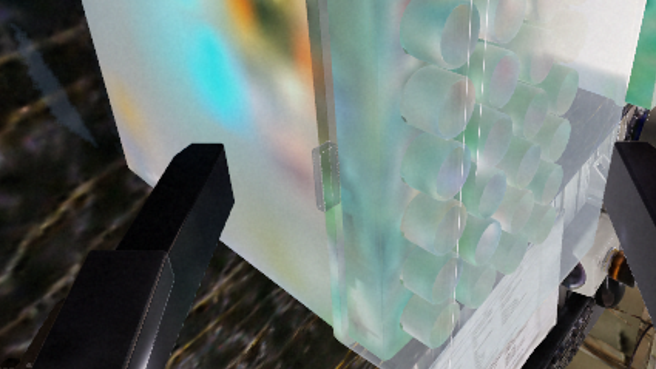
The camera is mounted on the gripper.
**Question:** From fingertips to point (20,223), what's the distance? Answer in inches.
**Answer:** roughly 6.4 inches

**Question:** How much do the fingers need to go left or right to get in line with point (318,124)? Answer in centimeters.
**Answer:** Close to 2.2 centimeters to the left.

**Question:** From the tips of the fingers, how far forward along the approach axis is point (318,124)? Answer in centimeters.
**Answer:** Approximately 0.8 centimeters.

